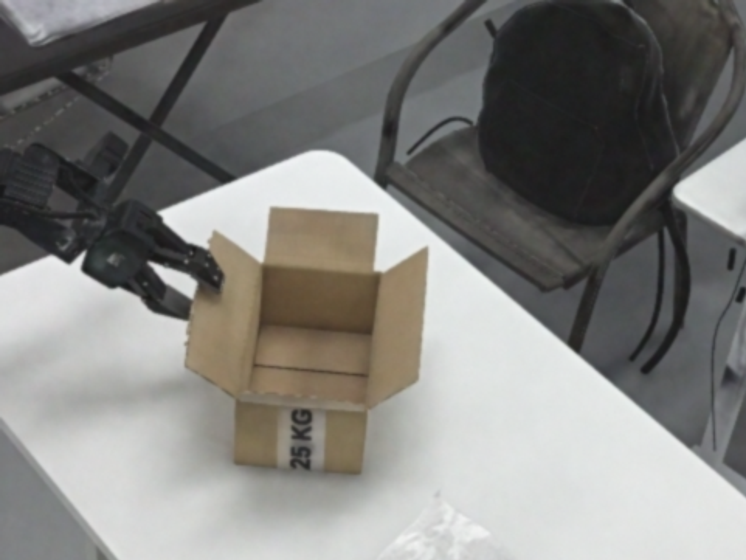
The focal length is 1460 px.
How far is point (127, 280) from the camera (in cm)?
152.2
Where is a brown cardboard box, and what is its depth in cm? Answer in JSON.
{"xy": [301, 304], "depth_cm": 170.8}
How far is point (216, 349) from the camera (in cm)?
152.3
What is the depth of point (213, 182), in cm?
316.7
